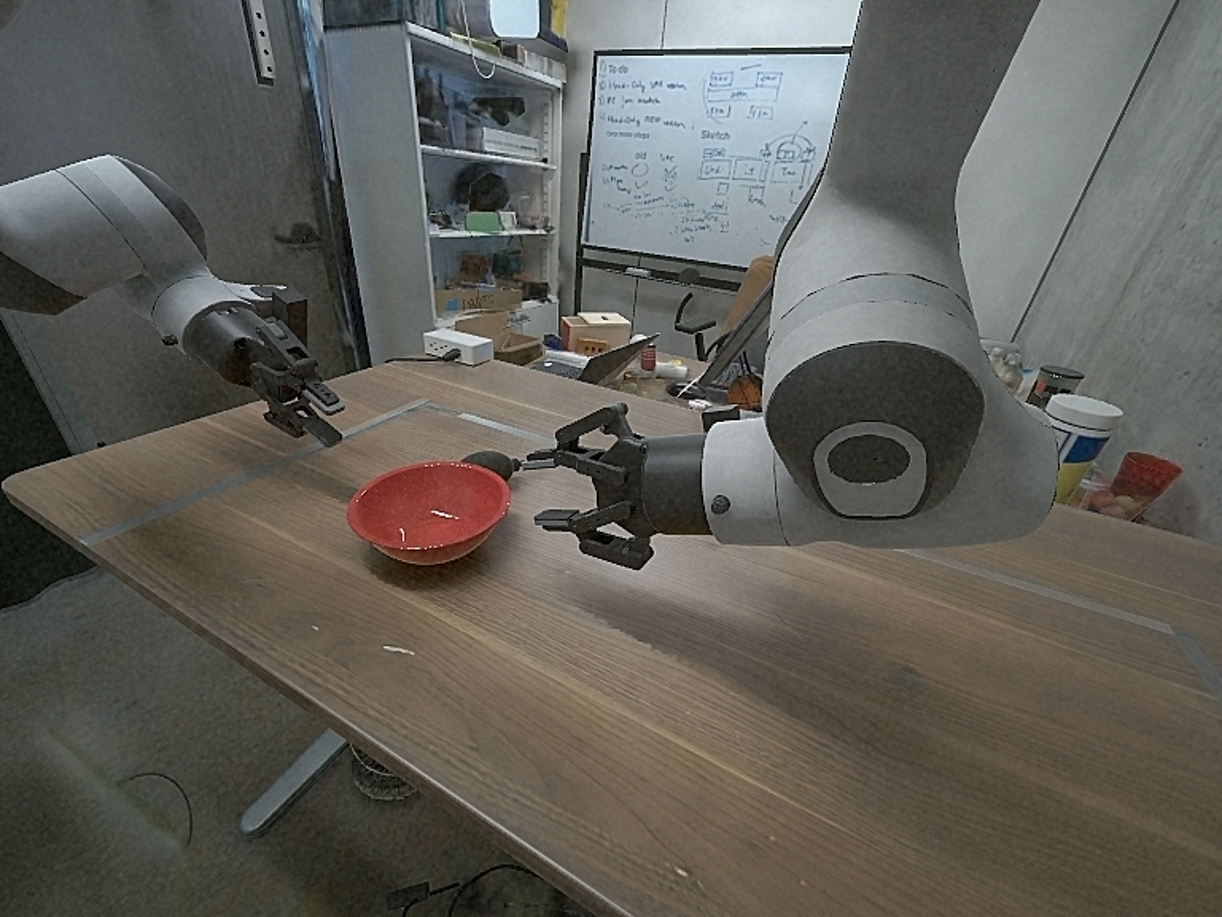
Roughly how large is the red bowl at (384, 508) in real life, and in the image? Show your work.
Actual size ≈ 15.6 cm
Edge pixels: (346, 513), (505, 513)
Size in pixels = 505 - 346 = 159 px
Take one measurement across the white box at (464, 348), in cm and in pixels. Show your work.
Actual size ≈ 15.7 cm
Edge pixels: (423, 338), (493, 356)
Size in pixels = √((493 - 423)² + (356 - 338)²) = 72 px
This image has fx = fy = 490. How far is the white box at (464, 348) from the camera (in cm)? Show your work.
Depth = focal length × actual size / size in pixels = 490 × 15.7 / 72 = 106.8 cm
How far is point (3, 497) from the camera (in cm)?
137.2
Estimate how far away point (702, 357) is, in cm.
213.7
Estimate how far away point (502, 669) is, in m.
0.41
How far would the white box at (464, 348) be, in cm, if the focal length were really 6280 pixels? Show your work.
Depth = focal length × actual size / size in pixels = 6280 × 15.7 / 72 = 1369.4 cm
